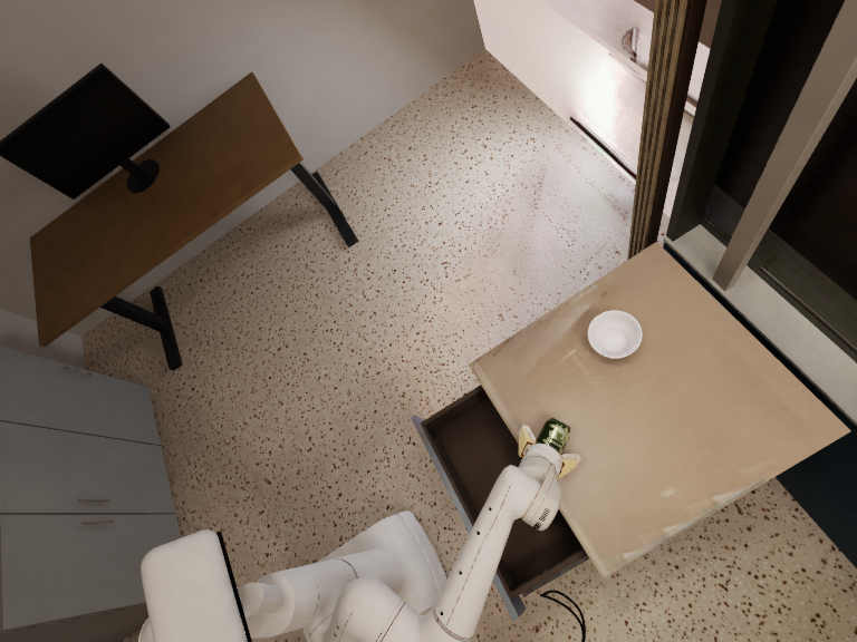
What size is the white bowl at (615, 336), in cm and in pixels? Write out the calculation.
Physical size ≈ 11.8 cm
Edges: (614, 311), (614, 358)
Apparent size = 358 − 311 = 47 px
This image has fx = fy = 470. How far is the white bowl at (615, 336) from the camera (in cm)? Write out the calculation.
Depth = focal length × physical size ÷ apparent size = 470 × 11.8 ÷ 47 = 118.0 cm
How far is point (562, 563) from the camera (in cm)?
116.0
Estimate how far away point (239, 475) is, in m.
2.409
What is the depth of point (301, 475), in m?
2.295
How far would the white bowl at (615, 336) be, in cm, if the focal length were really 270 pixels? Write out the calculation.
Depth = focal length × physical size ÷ apparent size = 270 × 11.8 ÷ 47 = 67.8 cm
